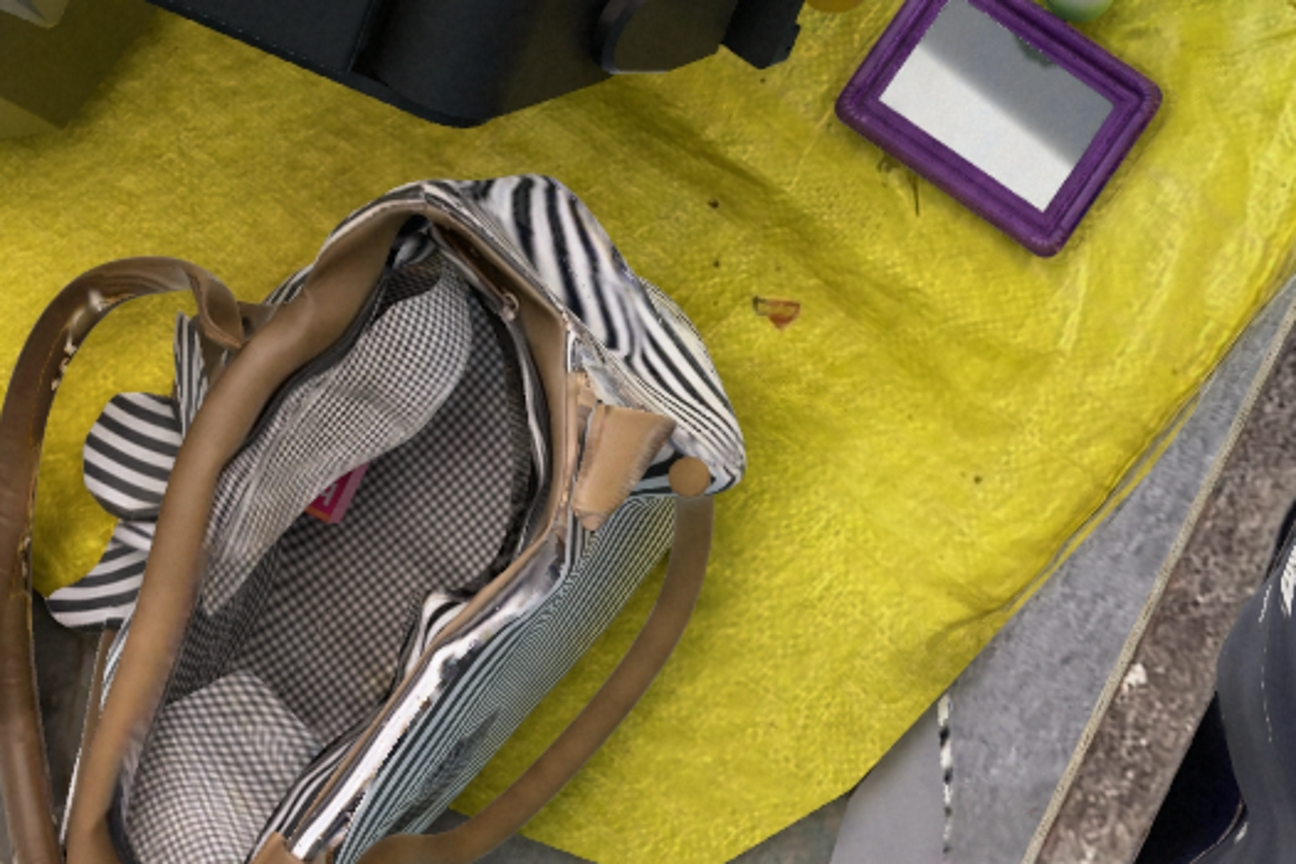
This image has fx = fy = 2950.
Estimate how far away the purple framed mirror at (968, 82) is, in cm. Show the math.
Actual size: about 11.9 cm
Opposite edges: (886, 26), (1110, 179)
Size in the image = sqrt((1110 - 886)^2 + (179 - 26)^2) = 271 px
Distance = focal length * actual size / size in the image = 2950 * 11.9 / 271 = 129.5 cm
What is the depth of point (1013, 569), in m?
1.285
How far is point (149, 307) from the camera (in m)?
1.312
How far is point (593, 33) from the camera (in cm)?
103.9
